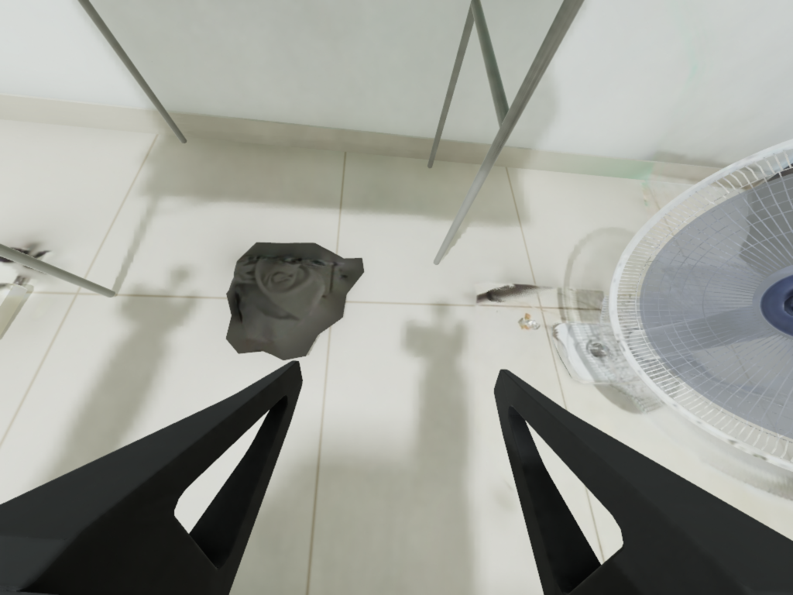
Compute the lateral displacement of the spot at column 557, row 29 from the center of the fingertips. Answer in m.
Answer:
0.163 m right
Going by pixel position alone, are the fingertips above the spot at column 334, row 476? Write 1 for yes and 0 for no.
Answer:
1
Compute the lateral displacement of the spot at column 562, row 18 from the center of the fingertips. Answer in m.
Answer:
0.164 m right
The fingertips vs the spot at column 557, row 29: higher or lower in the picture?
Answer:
lower
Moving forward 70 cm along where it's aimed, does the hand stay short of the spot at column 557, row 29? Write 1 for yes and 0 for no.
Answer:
0
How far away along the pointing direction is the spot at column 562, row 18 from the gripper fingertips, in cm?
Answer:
28.9 cm
